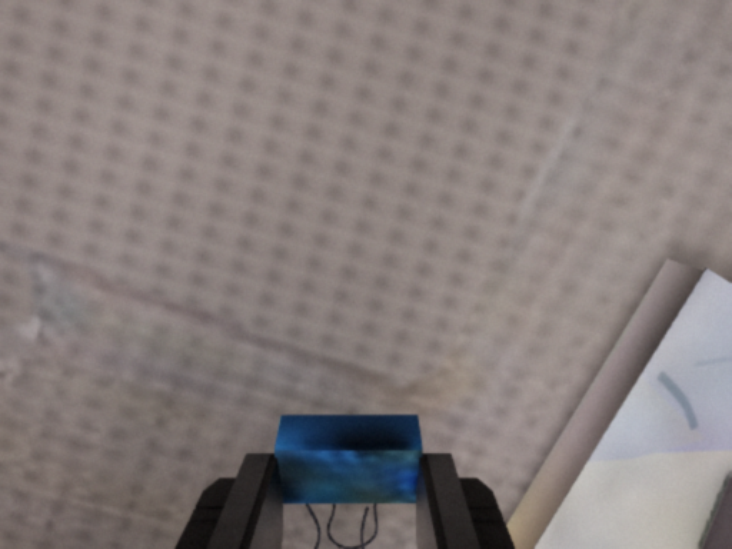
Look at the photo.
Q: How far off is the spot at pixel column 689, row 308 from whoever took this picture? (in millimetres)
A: 187 millimetres
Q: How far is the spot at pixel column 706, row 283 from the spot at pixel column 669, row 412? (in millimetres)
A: 40 millimetres
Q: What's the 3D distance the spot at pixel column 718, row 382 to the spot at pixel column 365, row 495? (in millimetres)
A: 120 millimetres
